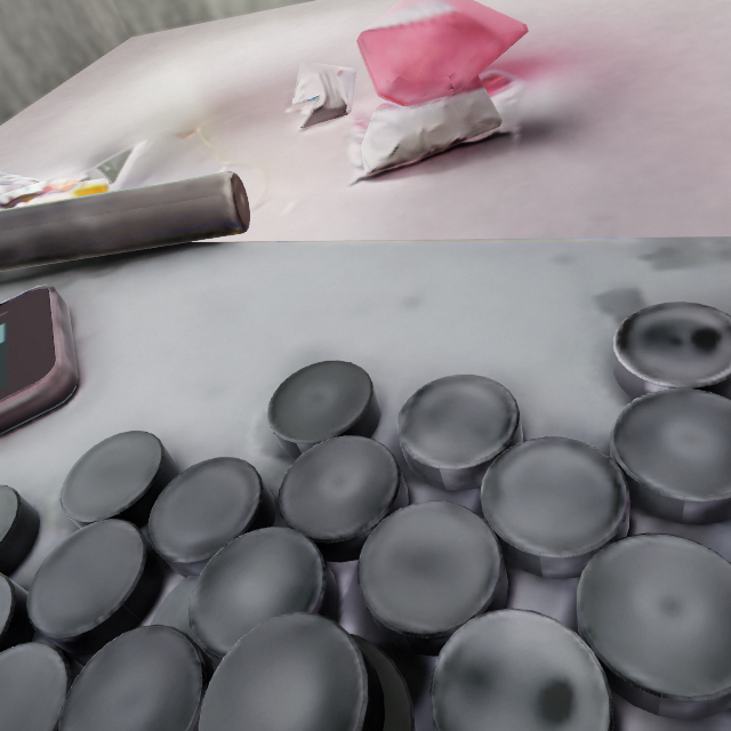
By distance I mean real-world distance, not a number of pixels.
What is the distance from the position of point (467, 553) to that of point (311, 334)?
0.11 meters

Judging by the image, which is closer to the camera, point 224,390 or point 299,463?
point 299,463

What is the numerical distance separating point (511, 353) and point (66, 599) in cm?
14.3

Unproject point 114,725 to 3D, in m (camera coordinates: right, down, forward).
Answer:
(-0.053, 0.076, 0.134)

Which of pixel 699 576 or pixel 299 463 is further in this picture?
pixel 299 463

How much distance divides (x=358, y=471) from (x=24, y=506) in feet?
0.35

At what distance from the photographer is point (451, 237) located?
58.77 inches

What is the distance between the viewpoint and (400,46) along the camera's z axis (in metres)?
1.55

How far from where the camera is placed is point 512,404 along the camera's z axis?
0.556 ft

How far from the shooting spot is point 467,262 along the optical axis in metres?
0.24

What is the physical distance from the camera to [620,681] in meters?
0.12

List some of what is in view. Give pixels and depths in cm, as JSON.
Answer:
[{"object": "grey disc", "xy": [535, 488], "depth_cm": 15.0}, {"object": "mallet", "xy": [117, 213], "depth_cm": 29.2}]

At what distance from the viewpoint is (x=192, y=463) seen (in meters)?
0.20

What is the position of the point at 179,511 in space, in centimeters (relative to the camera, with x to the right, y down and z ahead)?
(-5.1, 4.0, 17.3)

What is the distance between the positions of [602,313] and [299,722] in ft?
0.48

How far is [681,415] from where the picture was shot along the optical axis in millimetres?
153

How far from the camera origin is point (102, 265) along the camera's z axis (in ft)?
1.04
